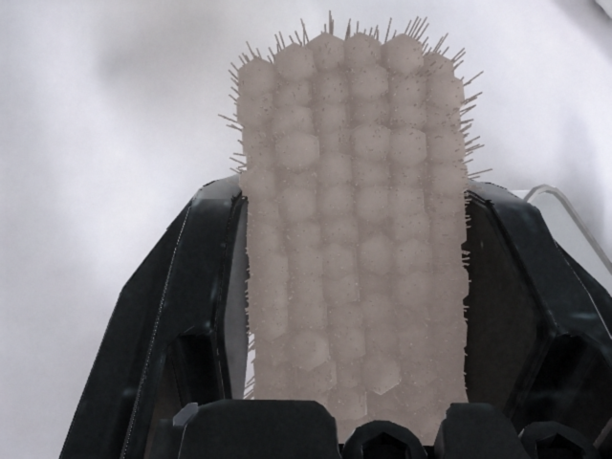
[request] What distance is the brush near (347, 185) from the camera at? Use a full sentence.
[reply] The camera's distance to the brush near (347, 185) comes out to 8.5 centimetres.
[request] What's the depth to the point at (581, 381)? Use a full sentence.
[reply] The estimated depth of the point at (581, 381) from the camera is 6.1 centimetres.
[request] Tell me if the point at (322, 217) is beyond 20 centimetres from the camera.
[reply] No
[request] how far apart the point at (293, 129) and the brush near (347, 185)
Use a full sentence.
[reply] From the point at (293, 129) to the brush near (347, 185) it is 1.2 centimetres.
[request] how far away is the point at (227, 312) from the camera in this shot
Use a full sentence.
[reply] In this image, the depth of the point at (227, 312) is roughly 6.4 centimetres.
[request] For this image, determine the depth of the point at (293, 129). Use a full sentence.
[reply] The point at (293, 129) has a depth from the camera of 8.3 centimetres.
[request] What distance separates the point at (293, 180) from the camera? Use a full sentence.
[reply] Measured from the camera, the point at (293, 180) is 8.3 centimetres away.
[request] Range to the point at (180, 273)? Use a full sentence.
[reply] Judging by eye, the point at (180, 273) is 6.5 centimetres from the camera.
